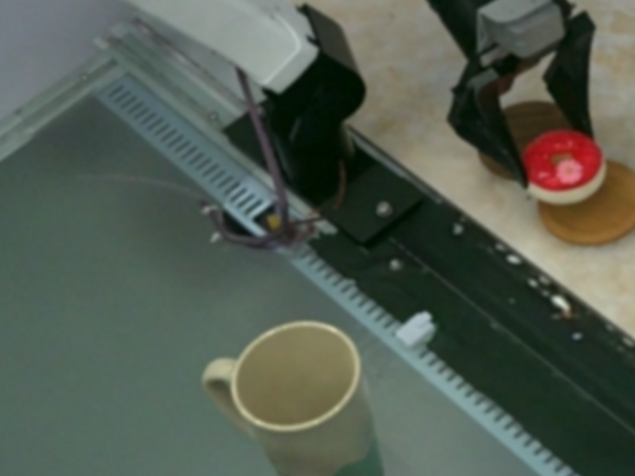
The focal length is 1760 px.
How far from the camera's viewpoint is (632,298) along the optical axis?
1.371 meters

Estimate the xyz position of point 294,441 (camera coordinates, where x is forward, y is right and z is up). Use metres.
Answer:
(1.198, -0.015, -0.138)

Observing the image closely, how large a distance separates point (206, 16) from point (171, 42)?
340mm

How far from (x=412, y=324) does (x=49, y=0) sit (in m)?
0.514

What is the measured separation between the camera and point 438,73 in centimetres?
158.1

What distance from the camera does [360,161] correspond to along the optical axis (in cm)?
151.4

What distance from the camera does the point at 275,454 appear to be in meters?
1.224

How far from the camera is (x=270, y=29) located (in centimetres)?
137.4

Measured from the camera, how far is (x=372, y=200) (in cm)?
148.1

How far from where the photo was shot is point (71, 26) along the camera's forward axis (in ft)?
5.558

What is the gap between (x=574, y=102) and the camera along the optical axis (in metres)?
1.396

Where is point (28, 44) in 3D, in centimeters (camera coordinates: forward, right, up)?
(167.2, -27.3, 18.3)

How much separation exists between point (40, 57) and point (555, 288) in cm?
58.2
